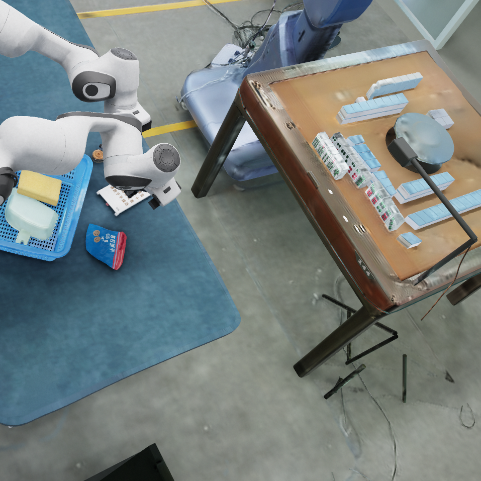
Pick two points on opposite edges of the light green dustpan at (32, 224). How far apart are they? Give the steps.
Real span ~ 14.7 cm
Endpoints: (5, 209), (52, 236)
Span in pixels = sqrt((52 - 5)**2 + (236 - 209)**2) = 54 px
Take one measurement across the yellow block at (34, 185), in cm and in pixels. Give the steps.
Real span ~ 11.6 cm
Endpoints: (19, 180), (59, 193)
Span in pixels = sqrt((59 - 19)**2 + (193 - 180)**2) = 42 px
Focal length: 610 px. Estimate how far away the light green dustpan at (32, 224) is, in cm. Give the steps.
Depth = focal length * real span / span in pixels = 610 * 14.7 / 54 = 166.1 cm
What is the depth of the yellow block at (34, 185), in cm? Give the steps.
Depth = focal length * real span / span in pixels = 610 * 11.6 / 42 = 168.5 cm
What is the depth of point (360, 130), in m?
2.223
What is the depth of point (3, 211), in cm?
169.5
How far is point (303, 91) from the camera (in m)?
2.257
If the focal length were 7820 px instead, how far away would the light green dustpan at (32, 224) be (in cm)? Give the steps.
Depth = focal length * real span / span in pixels = 7820 * 14.7 / 54 = 2128.8 cm
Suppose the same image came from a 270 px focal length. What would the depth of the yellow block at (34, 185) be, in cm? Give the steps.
Depth = focal length * real span / span in pixels = 270 * 11.6 / 42 = 74.6 cm
